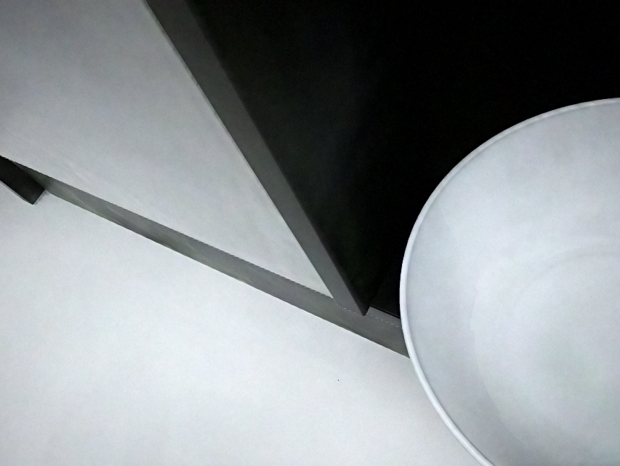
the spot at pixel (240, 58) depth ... 111 mm
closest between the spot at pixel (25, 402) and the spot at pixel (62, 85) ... The spot at pixel (62, 85)
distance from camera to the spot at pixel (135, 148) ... 180 mm
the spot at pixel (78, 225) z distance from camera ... 393 mm
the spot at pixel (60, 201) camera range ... 410 mm
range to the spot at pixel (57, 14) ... 126 mm
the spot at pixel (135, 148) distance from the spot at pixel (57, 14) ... 59 mm
